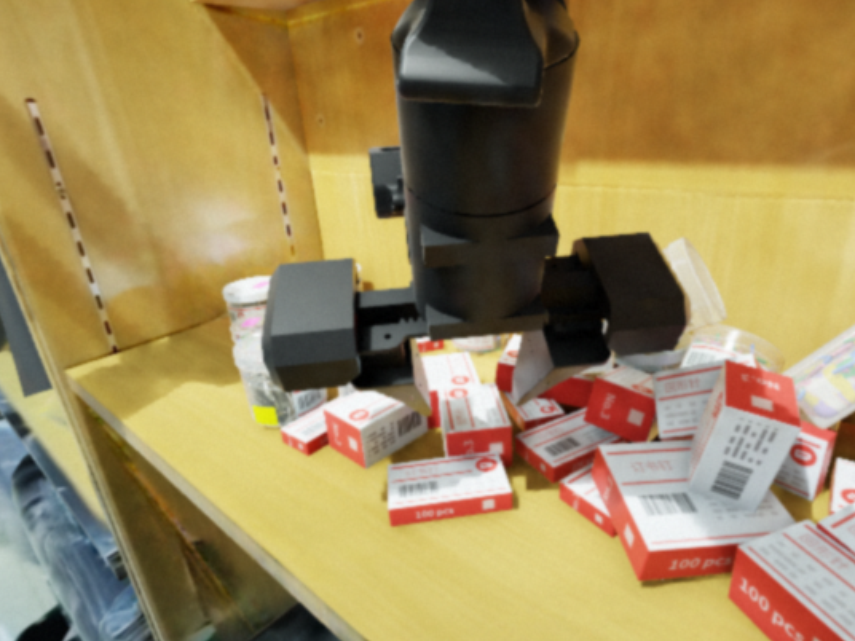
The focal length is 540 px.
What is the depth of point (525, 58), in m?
0.13
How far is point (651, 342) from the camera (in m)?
0.24
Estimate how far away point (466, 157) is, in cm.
16.2
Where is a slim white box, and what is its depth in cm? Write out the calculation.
Pixel: (476, 488)
Edge pixels: (387, 496), (507, 479)
Span in pixels = sqrt((507 - 387)**2 + (496 - 479)**2) = 121 px
Physical span ~ 6.3 cm
Depth = focal length * physical span / span in pixels = 540 * 6.3 / 121 = 28.1 cm
